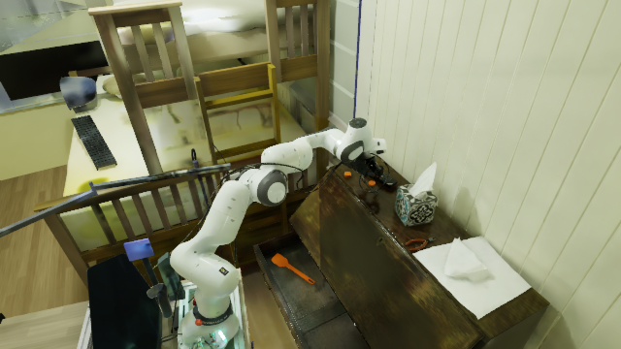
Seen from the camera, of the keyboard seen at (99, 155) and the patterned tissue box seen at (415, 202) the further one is the keyboard.
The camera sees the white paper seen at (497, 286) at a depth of 1.3 m.
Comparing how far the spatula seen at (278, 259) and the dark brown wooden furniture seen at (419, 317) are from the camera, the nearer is the dark brown wooden furniture.
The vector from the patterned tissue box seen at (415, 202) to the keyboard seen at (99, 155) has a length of 1.9 m.
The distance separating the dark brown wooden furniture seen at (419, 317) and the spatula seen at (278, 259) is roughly 0.8 m.
